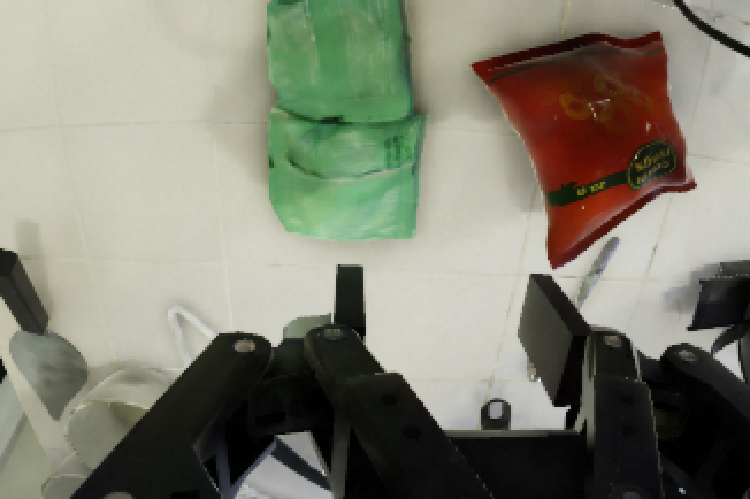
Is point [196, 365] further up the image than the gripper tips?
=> No.
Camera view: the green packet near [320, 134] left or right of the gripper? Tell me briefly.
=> Left, that's it.
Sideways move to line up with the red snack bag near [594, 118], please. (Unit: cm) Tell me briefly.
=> Probably 10.6 cm right.
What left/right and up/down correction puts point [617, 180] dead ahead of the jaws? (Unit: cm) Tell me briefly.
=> About 12.1 cm right and 0.2 cm up.
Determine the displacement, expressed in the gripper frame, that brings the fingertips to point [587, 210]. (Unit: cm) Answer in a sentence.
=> The TCP reaches point [587, 210] after a tool-frame translation of 10.5 cm right, 1.7 cm down and 13.8 cm forward.
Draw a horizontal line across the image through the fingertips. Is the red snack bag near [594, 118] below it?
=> No.
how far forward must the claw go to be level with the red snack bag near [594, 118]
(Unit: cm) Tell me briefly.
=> Roughly 14.6 cm.
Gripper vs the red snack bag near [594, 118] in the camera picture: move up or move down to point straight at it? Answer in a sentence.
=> Head up to aim at the red snack bag near [594, 118].
